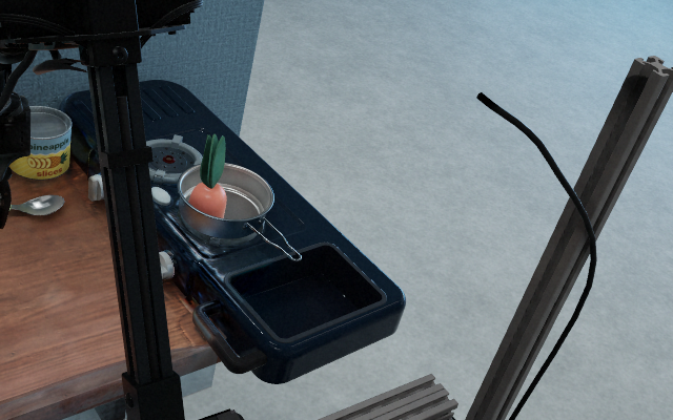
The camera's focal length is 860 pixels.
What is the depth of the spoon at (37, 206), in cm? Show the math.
True size ≈ 4.4 cm
Edge pixels: (21, 211), (63, 200)
Size in the image = √((63 - 21)² + (211 - 200)²) = 43 px
Depth = focal length · true size / size in the image = 860 · 4.4 / 43 = 88.0 cm
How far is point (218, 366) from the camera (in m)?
1.711
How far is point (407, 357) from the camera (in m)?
1.851
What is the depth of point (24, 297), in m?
0.803
